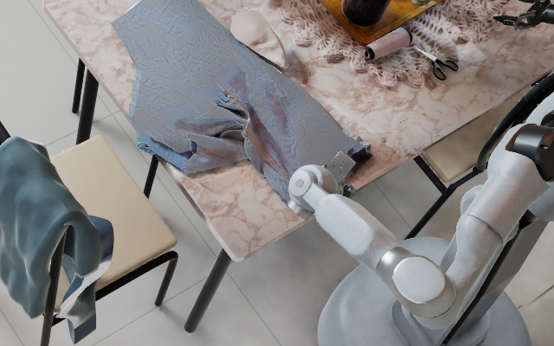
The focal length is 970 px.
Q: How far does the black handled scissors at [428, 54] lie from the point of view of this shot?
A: Approx. 2.53 m.
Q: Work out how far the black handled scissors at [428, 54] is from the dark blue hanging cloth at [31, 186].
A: Approx. 1.16 m.
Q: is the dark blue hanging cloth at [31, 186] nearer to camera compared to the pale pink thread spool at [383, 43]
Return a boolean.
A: True
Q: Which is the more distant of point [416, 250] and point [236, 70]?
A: Point [416, 250].
